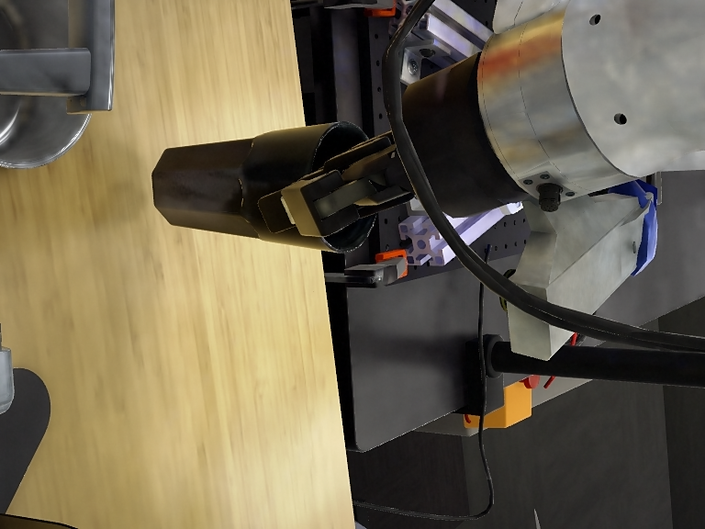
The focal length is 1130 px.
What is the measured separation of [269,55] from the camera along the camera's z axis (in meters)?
0.875

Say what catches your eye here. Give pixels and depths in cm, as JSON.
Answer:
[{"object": "grey toaster oven", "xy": [54, 67], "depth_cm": 37.6}]

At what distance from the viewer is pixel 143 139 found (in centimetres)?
76.1

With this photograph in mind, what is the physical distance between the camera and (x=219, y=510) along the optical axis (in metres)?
0.829

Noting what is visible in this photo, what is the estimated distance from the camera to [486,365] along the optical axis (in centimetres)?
124.8

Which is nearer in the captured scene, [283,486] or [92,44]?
[92,44]

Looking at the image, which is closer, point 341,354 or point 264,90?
point 264,90

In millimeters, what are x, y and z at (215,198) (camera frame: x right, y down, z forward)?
(-83, -40, 681)

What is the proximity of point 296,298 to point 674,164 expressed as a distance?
1.270 feet

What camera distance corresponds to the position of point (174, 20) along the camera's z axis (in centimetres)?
78.6

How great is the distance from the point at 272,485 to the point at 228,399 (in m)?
0.090

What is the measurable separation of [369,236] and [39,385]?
474 mm

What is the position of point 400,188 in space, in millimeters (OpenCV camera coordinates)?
(24, -37, 551)

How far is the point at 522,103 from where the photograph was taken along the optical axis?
0.488m

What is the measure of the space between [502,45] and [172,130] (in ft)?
1.116

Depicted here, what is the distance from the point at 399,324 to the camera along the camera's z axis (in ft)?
3.770

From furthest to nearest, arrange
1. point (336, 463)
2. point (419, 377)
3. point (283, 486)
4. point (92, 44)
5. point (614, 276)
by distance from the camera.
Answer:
point (419, 377) → point (336, 463) → point (283, 486) → point (614, 276) → point (92, 44)

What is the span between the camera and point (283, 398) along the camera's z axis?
893 mm
